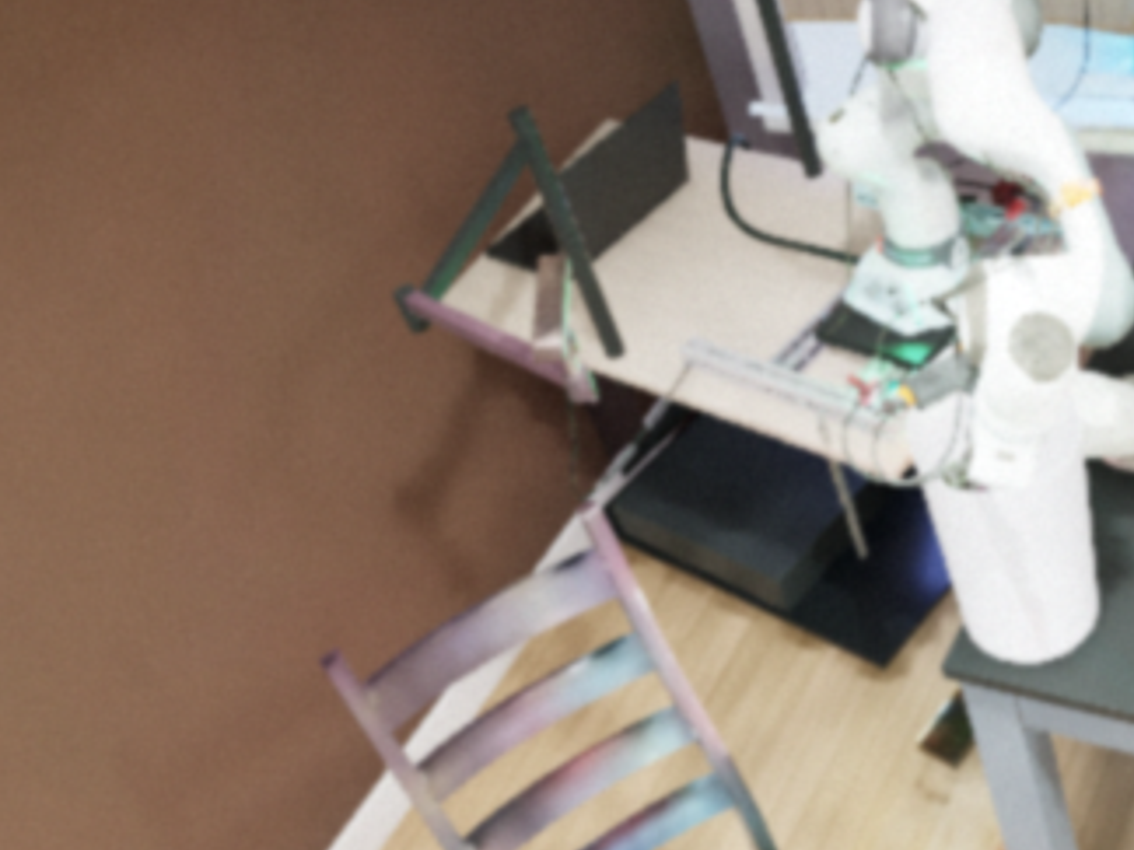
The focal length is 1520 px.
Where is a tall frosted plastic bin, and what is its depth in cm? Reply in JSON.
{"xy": [992, 571], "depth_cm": 166.5}
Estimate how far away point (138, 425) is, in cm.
223.8
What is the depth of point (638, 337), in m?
2.520
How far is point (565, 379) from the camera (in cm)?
170.5
